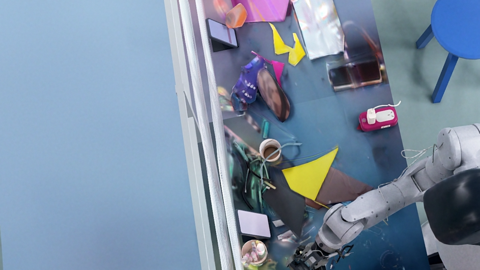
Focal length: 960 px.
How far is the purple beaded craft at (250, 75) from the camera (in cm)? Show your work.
Real size: about 16.5 cm
Edges: (241, 100), (258, 55)
Apparent size = sqrt((258 - 241)^2 + (100 - 55)^2) = 48 px
Distance = focal length * real size / apparent size = 960 * 16.5 / 48 = 330.0 cm
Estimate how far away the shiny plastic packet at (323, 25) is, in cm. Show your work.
Real size: about 13.4 cm
Edges: (301, 32), (339, 21)
Apparent size = sqrt((339 - 301)^2 + (32 - 21)^2) = 40 px
Distance = focal length * real size / apparent size = 960 * 13.4 / 40 = 321.6 cm
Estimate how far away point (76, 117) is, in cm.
325.1
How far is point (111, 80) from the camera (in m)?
3.285
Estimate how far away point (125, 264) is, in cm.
307.1
